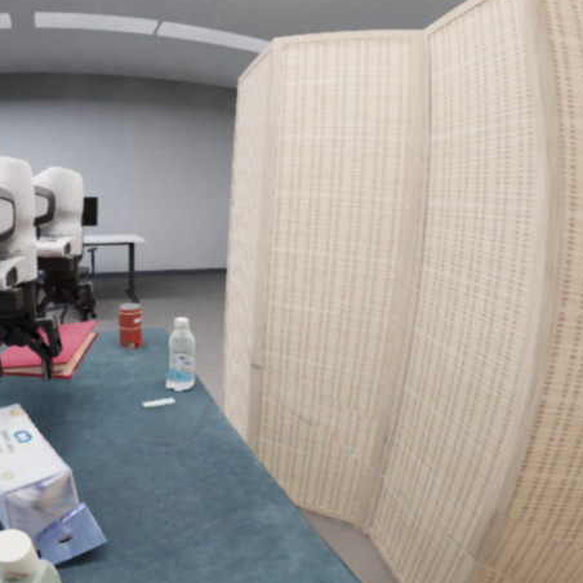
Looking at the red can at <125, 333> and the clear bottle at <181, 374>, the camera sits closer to the clear bottle.
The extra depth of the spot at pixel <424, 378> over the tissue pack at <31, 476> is 0.711 meters.
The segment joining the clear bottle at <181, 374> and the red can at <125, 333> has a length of 0.308 meters.
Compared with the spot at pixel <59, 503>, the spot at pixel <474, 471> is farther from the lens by 0.458 meters.
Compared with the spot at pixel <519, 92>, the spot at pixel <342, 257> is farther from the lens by 0.539 meters.
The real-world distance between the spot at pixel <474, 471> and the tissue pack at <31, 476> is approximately 0.898 meters.
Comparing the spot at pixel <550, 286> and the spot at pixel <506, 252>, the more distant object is the spot at pixel <506, 252>.
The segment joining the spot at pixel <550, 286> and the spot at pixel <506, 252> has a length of 0.137 meters.
